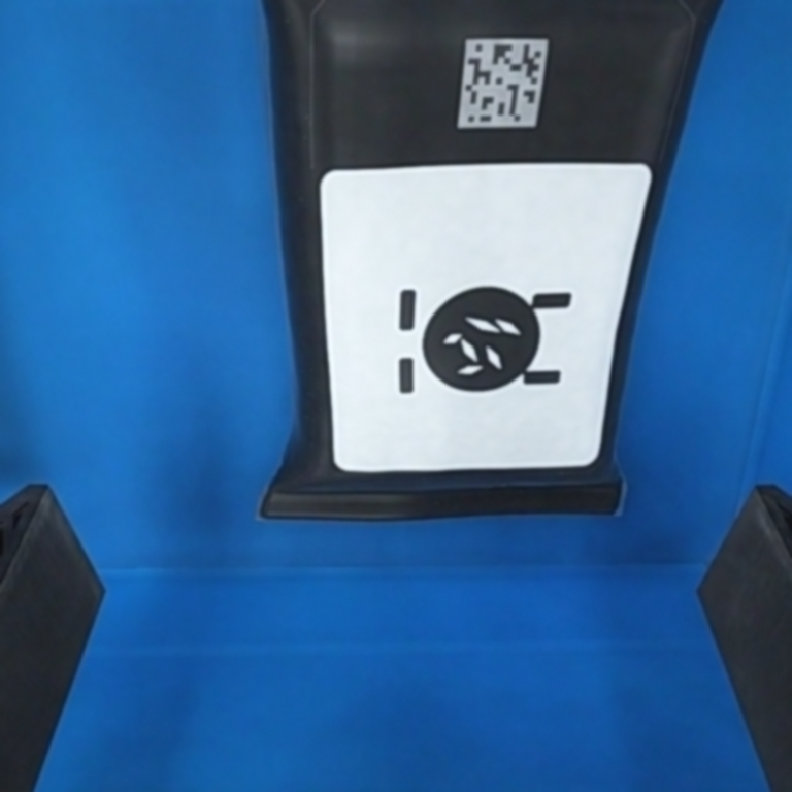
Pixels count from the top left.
Prompt: Quick one: fingertip distance to the spot at x=298, y=4? Measure in cm.
Response: approx. 6.9 cm

Prompt: How far is the spot at x=57, y=157 beyond where the jaws currently end, along the gripper axis? Measure in cm.
Response: approx. 6.6 cm

Prompt: Along the approach direction, how far is the spot at x=45, y=311 past the fingertips? Measure in cm.
Response: approx. 5.4 cm

Prompt: So is the spot at x=45, y=311 left of the fingers, or right of them?
Response: left

Prompt: In this picture, the spot at x=57, y=157 is left of the gripper or right?
Response: left

